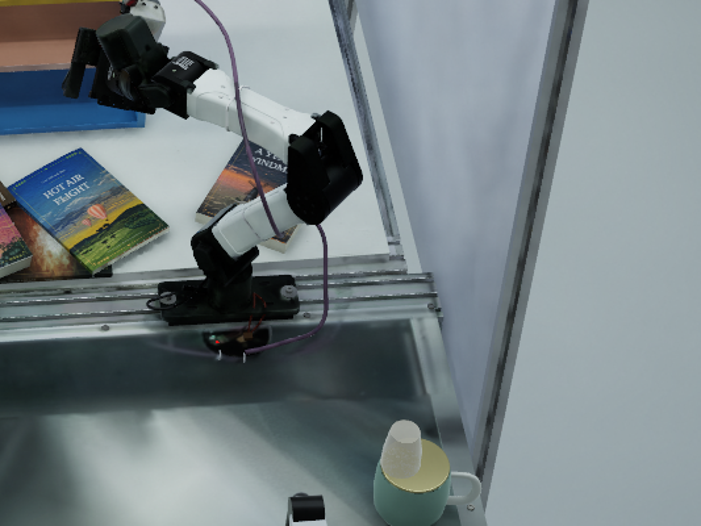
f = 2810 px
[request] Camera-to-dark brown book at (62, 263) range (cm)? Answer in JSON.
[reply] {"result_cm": 410}
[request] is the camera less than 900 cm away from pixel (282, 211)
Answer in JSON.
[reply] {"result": true}
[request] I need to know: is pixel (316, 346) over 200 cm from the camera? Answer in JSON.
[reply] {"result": true}
